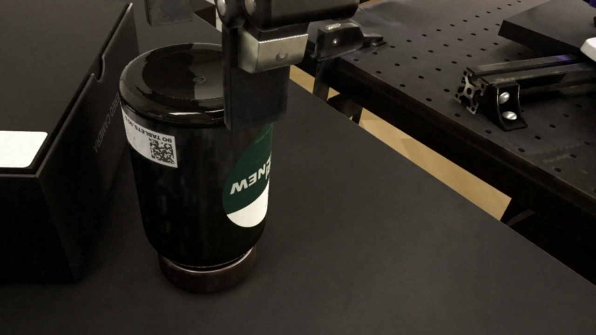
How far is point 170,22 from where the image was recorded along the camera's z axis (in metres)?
0.215

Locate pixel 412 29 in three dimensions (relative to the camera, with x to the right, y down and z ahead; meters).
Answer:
(0.136, -0.164, 0.534)

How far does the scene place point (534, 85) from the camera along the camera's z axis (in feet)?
1.325

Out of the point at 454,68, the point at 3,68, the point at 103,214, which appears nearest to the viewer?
the point at 3,68

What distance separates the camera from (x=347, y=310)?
24.0 cm

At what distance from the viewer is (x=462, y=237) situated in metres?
0.289

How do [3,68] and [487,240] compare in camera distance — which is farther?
[487,240]

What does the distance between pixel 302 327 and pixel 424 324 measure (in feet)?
0.213

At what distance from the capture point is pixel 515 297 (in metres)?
0.256

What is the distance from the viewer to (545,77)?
1.322 feet

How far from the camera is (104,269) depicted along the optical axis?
0.245 m

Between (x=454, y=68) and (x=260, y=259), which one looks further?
(x=454, y=68)

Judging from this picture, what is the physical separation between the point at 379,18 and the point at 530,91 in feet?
0.682

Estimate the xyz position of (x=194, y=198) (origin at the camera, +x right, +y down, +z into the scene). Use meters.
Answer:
(-0.043, 0.013, 0.187)

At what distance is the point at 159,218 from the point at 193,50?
0.250 feet

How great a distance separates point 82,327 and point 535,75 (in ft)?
1.298

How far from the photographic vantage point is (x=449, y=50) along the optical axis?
1.633 feet
